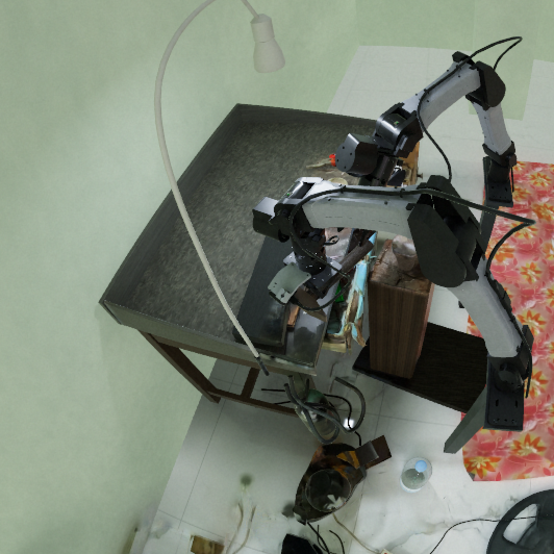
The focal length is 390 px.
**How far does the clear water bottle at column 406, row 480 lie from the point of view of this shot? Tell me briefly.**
100.1 centimetres or so.

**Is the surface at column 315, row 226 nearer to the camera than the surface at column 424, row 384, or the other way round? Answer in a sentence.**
The surface at column 315, row 226 is in front.

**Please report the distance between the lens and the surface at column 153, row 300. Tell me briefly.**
Looks like 101.3 centimetres.

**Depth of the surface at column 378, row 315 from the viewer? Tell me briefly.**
Close to 109.9 centimetres.

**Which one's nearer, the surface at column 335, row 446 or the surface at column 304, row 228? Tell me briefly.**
the surface at column 304, row 228

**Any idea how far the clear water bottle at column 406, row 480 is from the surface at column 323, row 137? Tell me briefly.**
Close to 114.3 centimetres.

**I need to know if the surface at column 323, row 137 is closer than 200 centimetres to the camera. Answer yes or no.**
yes

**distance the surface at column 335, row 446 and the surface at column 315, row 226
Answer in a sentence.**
I'd say 98.9 centimetres.

